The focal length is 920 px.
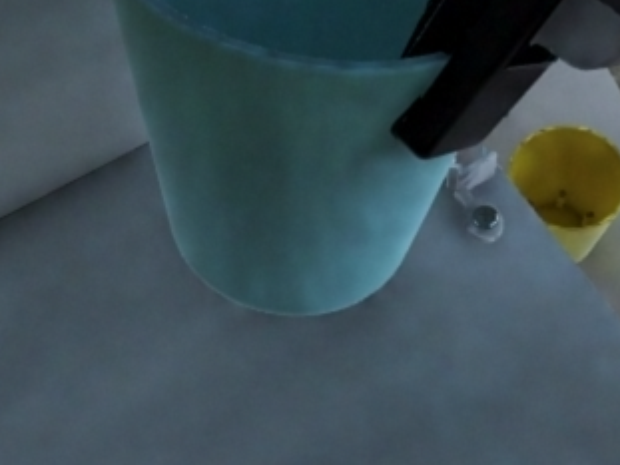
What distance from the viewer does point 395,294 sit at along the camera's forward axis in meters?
0.250

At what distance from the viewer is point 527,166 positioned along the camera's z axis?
24.06 inches

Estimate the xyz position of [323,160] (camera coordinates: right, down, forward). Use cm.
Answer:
(0.3, -1.2, 15.6)

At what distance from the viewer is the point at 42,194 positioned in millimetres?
277

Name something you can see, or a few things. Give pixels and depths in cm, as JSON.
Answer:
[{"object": "light blue cup", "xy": [290, 172], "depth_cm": 16.0}]

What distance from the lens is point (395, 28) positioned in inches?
8.21

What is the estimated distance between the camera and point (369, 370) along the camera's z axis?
24.1cm

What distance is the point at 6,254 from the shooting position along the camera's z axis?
0.886 feet

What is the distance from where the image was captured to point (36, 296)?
0.862 ft

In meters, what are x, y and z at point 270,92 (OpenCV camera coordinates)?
(-0.006, -0.021, 0.144)

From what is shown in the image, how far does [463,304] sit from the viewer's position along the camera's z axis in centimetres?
24.6
